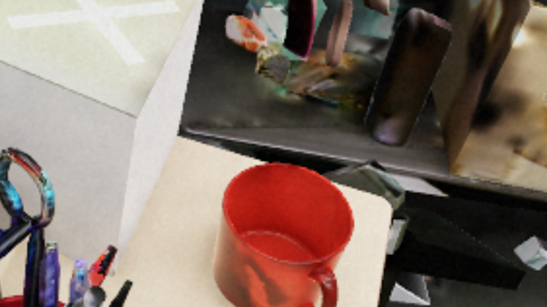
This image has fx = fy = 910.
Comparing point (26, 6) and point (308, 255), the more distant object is point (308, 255).
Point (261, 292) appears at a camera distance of 608 mm.
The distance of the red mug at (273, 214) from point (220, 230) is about 73 mm.
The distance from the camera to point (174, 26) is 600 mm.
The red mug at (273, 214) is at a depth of 676 mm.
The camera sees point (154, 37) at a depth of 587 mm.
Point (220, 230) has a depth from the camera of 612 mm.
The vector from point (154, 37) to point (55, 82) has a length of 79 mm.
